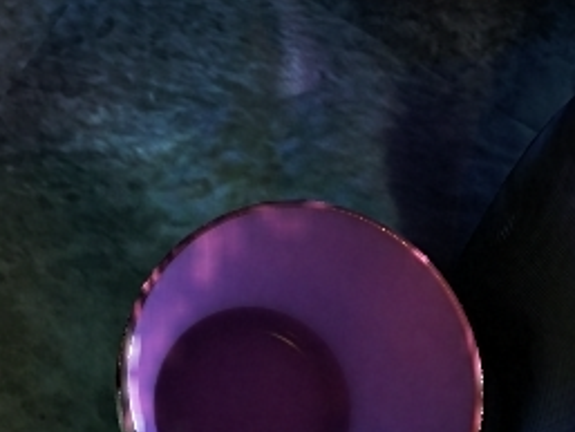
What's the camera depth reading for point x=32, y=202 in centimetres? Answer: 34.5 cm.
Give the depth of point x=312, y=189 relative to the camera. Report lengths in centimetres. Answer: 36.0 cm.
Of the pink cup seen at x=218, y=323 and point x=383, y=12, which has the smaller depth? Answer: The pink cup seen at x=218, y=323.
